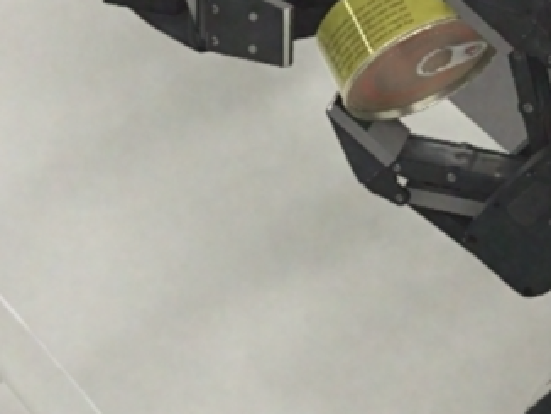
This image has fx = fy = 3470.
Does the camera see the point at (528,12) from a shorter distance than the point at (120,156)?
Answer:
yes
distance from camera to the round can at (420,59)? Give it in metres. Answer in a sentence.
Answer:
From the lens, the round can at (420,59) is about 1.51 m away.
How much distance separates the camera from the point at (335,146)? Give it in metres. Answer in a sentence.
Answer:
In this image, the depth of the point at (335,146) is roughly 1.87 m.
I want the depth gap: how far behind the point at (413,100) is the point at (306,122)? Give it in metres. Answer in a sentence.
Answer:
The point at (306,122) sits deeper in the scene than the point at (413,100), by 0.34 m.
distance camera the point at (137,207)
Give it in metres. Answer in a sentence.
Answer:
The point at (137,207) has a depth from the camera of 1.85 m.
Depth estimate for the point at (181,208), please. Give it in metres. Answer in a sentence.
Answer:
The estimated depth of the point at (181,208) from the camera is 1.85 m.
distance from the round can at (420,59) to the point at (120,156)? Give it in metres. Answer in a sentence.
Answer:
The real-world distance between the round can at (420,59) and the point at (120,156) is approximately 0.40 m.
